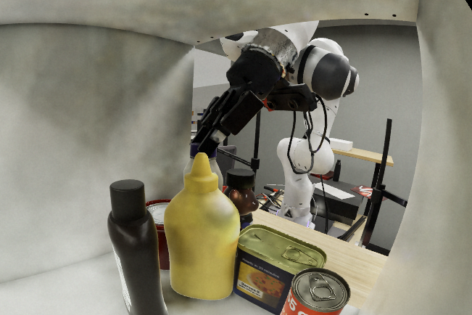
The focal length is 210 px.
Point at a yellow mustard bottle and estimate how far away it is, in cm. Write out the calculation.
Position in the image: (204, 248)
Opposite edges: (167, 243), (237, 243)
Apparent size = 237 - 167 = 70 px
Actual size: about 7.3 cm
Depth = focal length * actual size / apparent size = 210 * 7.3 / 70 = 21.9 cm
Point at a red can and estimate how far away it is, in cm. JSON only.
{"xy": [304, 308], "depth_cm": 12.7}
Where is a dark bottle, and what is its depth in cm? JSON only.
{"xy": [141, 287], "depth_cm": 14.8}
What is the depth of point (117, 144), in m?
0.28
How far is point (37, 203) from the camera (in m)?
0.21
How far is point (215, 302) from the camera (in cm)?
22.4
